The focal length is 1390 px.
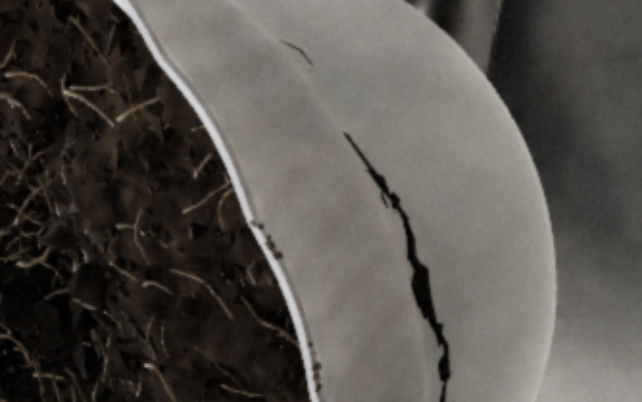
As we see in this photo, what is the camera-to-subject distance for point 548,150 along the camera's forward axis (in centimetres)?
22.1

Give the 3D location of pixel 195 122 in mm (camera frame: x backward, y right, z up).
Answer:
(-142, -13, 8)

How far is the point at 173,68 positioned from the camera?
101mm

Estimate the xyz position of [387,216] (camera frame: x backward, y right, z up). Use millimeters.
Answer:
(-133, 6, -1)

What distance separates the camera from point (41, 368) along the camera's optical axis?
174mm

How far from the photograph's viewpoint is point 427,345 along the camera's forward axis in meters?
0.14

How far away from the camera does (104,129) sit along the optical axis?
15.1 cm

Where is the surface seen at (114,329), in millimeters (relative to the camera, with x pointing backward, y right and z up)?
(-160, -24, -15)

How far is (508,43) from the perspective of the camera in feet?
0.72

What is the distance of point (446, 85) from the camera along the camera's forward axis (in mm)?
158

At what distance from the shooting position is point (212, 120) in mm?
99

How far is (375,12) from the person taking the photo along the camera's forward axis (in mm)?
160

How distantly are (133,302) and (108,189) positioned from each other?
0.50 inches
